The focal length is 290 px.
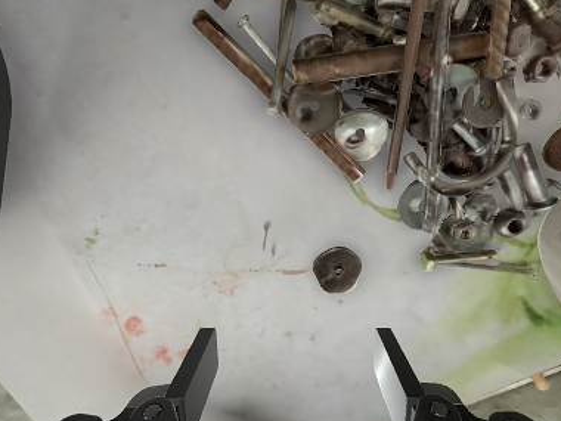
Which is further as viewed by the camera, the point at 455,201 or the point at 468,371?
the point at 468,371

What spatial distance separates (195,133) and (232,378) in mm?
179

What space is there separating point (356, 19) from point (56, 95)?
182 millimetres

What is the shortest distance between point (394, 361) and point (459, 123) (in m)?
0.133

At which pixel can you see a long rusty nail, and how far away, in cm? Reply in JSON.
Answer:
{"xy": [405, 86], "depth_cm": 14.5}

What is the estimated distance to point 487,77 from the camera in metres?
0.147

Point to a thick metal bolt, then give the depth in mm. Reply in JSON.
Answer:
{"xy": [526, 169], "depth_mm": 162}

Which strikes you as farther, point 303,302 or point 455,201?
point 303,302

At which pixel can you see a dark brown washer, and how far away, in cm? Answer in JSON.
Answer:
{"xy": [343, 259], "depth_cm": 19.1}

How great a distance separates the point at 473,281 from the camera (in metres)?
0.192

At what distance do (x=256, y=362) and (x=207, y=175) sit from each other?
141mm

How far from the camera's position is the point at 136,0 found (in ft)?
0.544

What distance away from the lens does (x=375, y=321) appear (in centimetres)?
20.4

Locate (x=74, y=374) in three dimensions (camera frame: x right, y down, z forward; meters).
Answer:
(-0.151, 0.120, 0.229)

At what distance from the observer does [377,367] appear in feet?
0.419

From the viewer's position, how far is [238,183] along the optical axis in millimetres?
187

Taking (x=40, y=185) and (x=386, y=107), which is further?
(x=40, y=185)

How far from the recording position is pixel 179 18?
16.6cm

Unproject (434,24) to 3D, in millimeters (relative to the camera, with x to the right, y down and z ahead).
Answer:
(80, -97, 139)

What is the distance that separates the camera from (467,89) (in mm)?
149
